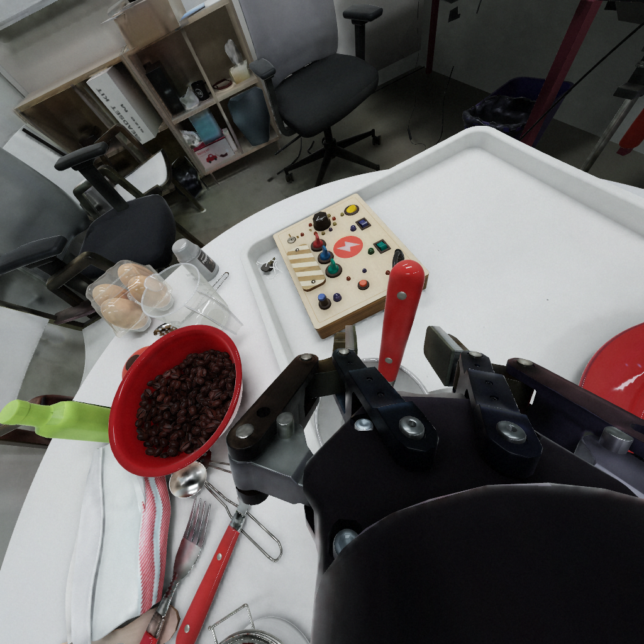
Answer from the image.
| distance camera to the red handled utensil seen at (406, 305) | 132 millimeters |
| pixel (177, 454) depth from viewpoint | 261 millimeters |
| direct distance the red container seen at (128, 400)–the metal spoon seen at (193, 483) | 125 millimeters |
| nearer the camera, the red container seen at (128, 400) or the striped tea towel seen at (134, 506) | The striped tea towel |
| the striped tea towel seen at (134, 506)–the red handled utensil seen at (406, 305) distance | 319 millimeters |
